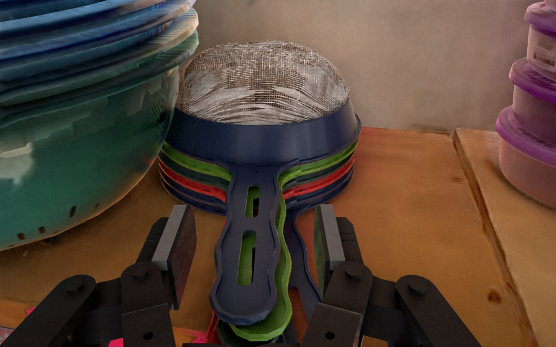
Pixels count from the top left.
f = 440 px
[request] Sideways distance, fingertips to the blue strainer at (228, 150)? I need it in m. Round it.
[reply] 0.02 to the left
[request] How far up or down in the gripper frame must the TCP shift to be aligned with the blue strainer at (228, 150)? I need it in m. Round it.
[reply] 0.01 down
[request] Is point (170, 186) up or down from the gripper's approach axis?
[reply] down
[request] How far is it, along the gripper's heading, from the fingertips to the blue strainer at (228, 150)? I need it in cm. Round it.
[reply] 10
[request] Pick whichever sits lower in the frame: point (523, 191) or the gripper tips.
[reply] the gripper tips
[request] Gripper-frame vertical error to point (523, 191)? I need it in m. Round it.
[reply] 0.05 down
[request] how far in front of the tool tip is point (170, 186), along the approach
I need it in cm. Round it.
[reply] 11
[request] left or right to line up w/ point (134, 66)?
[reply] left
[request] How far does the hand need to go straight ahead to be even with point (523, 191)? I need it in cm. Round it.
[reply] 11
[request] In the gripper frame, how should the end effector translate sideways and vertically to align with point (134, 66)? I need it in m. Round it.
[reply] 0.06 to the left / 0.05 up
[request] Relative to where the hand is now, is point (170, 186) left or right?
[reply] left
